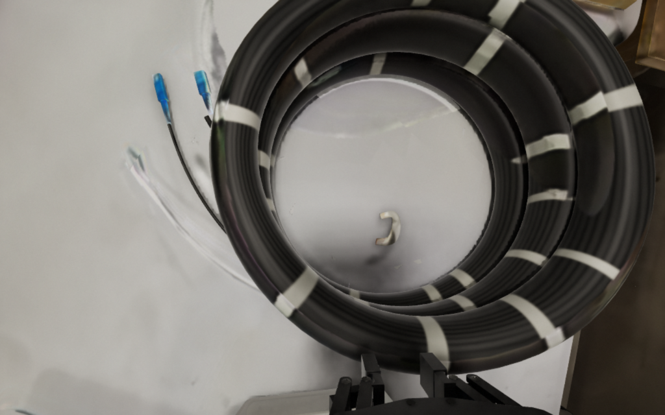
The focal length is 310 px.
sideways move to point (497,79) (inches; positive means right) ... +4.7
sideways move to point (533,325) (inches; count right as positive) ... +3.9
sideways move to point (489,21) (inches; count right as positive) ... +3.7
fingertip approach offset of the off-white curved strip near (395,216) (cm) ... 16.2
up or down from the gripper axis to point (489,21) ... up
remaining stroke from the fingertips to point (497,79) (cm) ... 10.1
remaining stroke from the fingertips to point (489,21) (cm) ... 6.9
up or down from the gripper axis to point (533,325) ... up
